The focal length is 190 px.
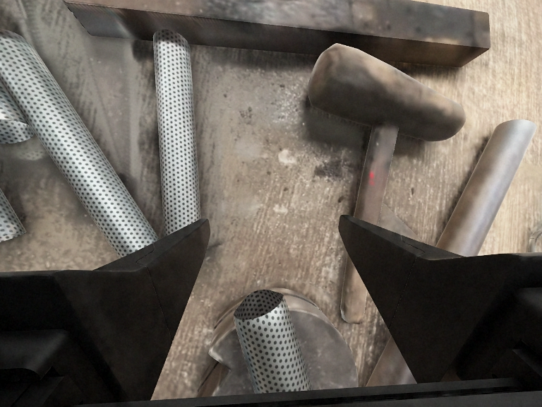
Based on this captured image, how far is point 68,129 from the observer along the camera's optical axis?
0.632 ft

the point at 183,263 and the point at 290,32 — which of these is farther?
the point at 290,32

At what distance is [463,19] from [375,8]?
0.503ft

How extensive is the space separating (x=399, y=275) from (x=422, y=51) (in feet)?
1.303

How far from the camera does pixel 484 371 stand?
0.049 metres

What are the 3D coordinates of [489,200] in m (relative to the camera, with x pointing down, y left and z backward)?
(-0.005, -0.317, -0.272)

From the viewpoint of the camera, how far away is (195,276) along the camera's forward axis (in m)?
0.090

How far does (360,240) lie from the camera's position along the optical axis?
91mm

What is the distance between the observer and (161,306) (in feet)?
0.217

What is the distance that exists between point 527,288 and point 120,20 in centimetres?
37.2

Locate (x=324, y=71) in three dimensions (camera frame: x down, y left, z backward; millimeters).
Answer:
(-153, -62, -216)

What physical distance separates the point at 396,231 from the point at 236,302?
0.259 metres

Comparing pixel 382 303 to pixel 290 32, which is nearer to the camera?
pixel 382 303

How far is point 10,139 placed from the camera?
0.692 feet

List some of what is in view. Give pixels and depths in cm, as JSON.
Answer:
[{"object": "long metal pipe", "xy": [480, 187], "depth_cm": 28.3}, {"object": "wooden mallet", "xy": [387, 104], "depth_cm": 23.2}, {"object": "silver perforated metal tube", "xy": [262, 343], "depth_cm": 14.8}]

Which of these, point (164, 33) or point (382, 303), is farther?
point (164, 33)

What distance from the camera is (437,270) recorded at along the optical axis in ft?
0.182

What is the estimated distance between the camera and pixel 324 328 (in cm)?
20.9
